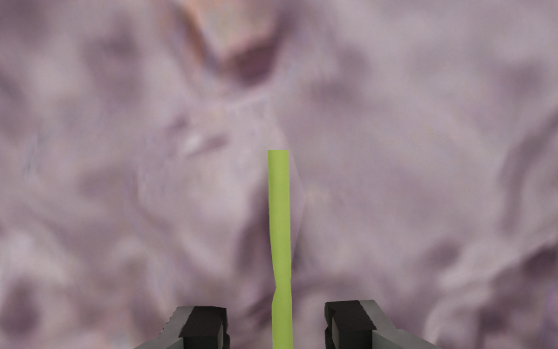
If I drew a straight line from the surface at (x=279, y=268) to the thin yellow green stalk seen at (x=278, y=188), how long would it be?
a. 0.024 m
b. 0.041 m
a
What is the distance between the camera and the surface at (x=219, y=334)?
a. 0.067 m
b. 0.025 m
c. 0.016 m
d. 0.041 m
a
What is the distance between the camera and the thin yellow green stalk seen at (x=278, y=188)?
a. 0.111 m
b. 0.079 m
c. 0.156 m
b
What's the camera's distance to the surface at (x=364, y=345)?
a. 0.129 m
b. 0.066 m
b
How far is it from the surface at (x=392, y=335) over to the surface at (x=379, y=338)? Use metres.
0.003 m.
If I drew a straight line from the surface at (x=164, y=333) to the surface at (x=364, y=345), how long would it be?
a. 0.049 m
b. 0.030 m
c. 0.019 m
a
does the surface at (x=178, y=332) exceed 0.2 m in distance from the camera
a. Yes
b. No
b
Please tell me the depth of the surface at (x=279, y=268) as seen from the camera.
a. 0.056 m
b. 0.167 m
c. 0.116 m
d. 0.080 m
d
